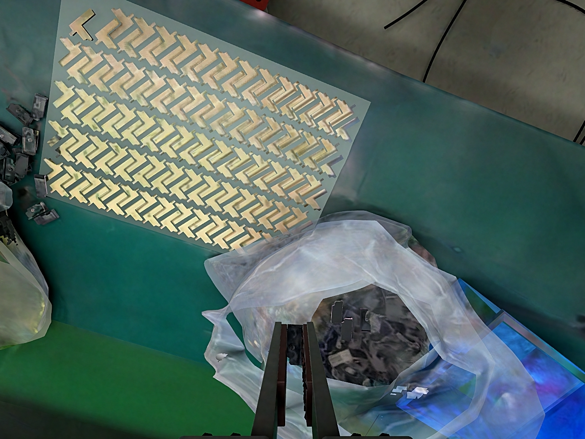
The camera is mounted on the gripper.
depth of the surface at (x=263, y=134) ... 30 cm
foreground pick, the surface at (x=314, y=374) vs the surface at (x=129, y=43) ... The surface at (x=314, y=374)
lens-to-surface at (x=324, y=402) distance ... 12 cm
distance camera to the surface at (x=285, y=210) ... 32 cm
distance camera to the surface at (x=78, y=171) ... 31 cm
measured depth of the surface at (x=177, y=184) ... 31 cm
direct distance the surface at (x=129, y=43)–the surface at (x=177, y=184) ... 12 cm
